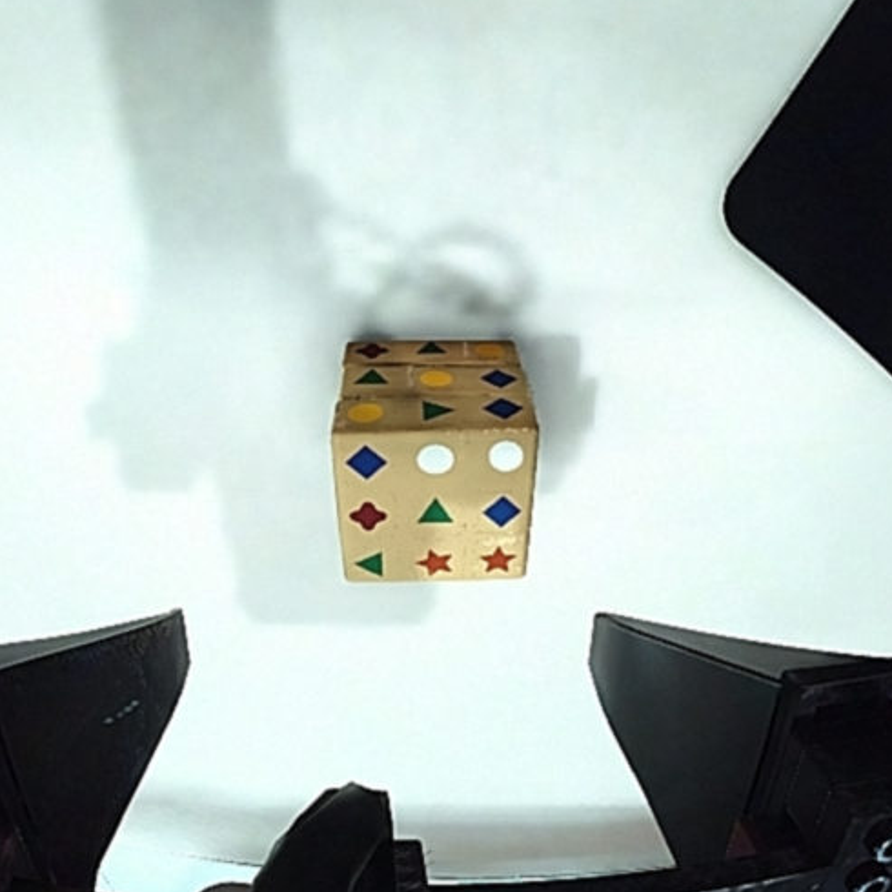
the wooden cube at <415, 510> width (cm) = 5.6
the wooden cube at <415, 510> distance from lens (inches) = 8.2
